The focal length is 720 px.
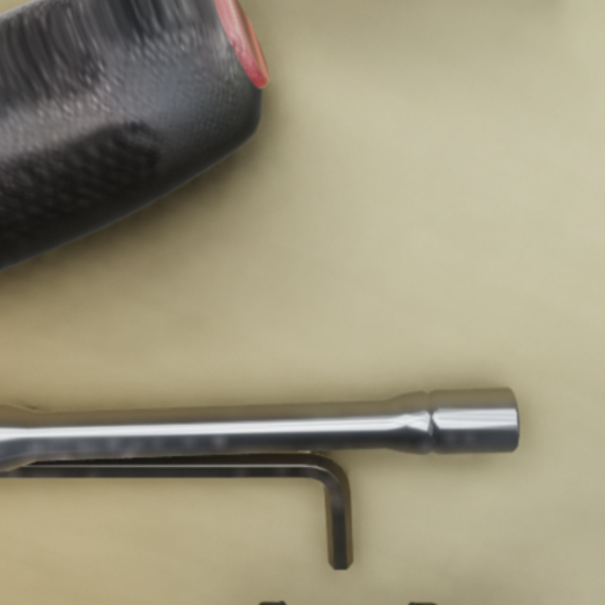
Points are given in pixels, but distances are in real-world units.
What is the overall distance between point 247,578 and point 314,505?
0.97 inches

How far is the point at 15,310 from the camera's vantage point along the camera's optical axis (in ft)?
0.444

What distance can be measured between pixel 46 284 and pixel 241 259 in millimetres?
36

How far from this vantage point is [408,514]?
14.8 cm

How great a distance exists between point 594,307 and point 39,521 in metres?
0.120

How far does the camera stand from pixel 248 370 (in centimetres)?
13.7

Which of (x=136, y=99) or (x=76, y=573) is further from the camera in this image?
(x=76, y=573)

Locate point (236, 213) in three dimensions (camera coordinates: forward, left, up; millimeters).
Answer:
(126, 11, 16)

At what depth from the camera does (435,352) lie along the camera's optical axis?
0.439 feet

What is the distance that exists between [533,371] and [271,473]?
2.14 inches

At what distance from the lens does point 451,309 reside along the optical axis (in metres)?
0.130

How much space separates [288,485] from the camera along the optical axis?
0.147 meters

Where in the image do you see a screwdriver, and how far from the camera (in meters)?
[46,80], 0.090 meters

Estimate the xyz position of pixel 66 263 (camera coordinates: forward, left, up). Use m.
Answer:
(0.131, 0.042, 0.007)

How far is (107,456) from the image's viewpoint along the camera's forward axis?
0.439ft

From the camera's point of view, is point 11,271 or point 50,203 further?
point 11,271

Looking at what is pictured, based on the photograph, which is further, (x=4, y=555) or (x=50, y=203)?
(x=4, y=555)

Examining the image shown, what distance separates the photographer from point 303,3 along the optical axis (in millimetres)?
113
